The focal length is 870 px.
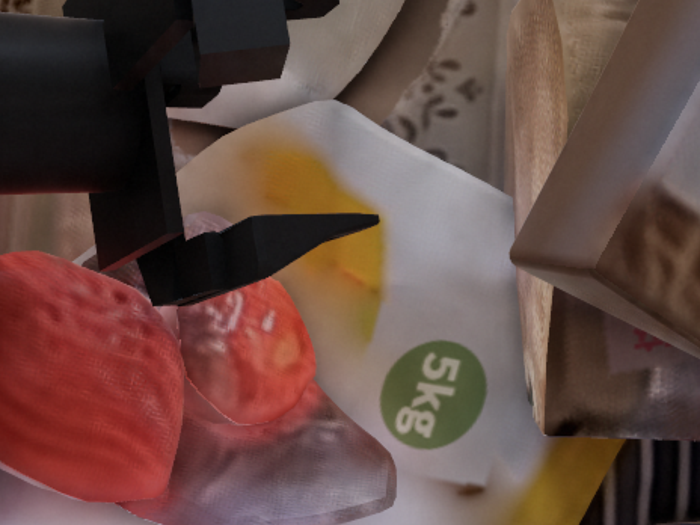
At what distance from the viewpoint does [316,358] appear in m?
0.43

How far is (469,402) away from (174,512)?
15.0 cm

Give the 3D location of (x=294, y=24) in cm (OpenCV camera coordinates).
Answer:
(-2.8, -12.0, 44.5)

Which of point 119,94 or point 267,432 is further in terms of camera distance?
point 267,432

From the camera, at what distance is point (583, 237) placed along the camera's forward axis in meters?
0.26

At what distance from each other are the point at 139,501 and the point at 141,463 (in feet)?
0.10

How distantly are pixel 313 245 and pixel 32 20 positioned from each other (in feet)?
0.38

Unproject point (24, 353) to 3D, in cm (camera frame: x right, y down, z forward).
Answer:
(-13.1, 3.7, 34.1)

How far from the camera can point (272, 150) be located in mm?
439

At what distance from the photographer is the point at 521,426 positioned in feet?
1.36

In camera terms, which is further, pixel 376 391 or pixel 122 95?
pixel 376 391

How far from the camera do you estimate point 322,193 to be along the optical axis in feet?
1.42

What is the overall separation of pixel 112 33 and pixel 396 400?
0.798 feet

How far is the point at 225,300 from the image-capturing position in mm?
394

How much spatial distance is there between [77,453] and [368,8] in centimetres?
25.9

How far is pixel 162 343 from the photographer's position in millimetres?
367

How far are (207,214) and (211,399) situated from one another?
0.10 meters

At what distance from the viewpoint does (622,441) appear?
415 mm

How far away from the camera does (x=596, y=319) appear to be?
0.33 m

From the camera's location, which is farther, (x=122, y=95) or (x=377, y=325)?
(x=377, y=325)

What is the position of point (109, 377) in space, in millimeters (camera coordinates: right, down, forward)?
(-99, 47, 350)

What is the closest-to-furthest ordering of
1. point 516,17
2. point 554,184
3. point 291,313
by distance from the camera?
point 554,184 → point 516,17 → point 291,313

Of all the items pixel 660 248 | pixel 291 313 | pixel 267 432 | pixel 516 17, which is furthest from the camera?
pixel 291 313
